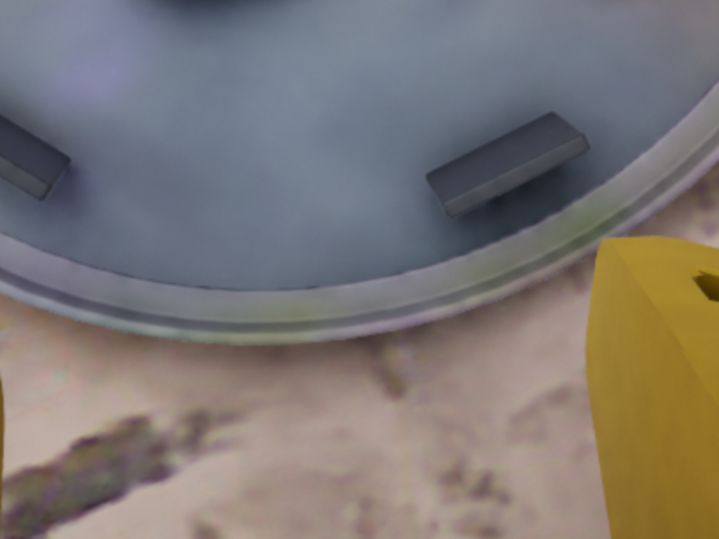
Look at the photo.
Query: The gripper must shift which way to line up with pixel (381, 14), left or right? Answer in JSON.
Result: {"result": "right"}
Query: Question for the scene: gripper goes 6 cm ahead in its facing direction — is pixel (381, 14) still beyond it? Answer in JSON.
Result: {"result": true}
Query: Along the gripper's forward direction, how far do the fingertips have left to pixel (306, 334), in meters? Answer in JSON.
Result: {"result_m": 0.08}
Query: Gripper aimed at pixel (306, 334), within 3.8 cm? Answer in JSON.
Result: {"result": false}
